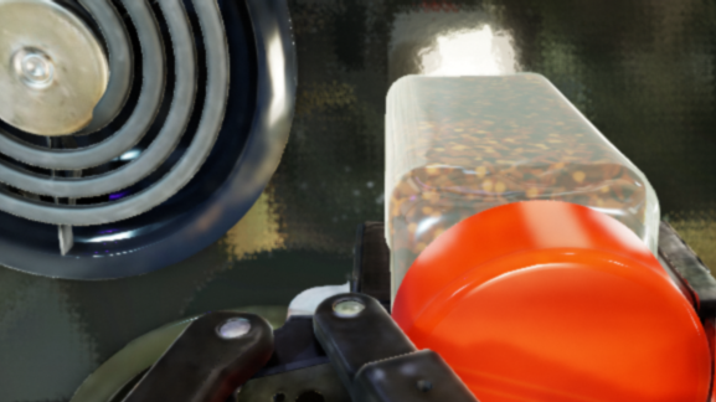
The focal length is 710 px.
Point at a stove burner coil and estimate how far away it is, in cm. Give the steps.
Location: (45, 50)
Edges: (113, 4), (113, 222)
Apparent size = 222 - 4 = 218 px
Real size ≈ 8.4 cm
Depth = focal length · real size / apparent size = 710 · 8.4 / 218 = 27.4 cm
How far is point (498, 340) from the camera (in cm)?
11.8
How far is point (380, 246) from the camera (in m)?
0.15
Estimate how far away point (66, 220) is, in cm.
28.7
